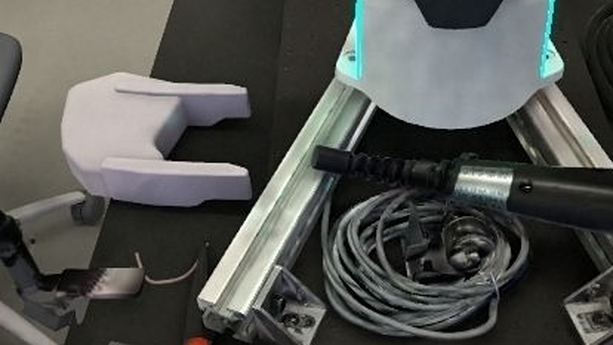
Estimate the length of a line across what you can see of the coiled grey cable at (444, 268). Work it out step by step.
Physical size ≈ 14.6 cm
Edges: (321, 247), (519, 282)
Size in pixels = sqrt((519 - 321)^2 + (282 - 247)^2) = 201 px
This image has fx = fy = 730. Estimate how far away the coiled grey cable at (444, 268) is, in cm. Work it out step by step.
Distance from the camera = focal length * physical size / size in pixels = 730 * 14.6 / 201 = 53.0 cm
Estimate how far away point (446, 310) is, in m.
0.51
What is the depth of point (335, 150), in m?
0.56
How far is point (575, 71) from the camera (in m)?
0.70
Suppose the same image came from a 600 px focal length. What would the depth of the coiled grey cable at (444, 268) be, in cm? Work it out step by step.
Distance from the camera = focal length * physical size / size in pixels = 600 * 14.6 / 201 = 43.6 cm
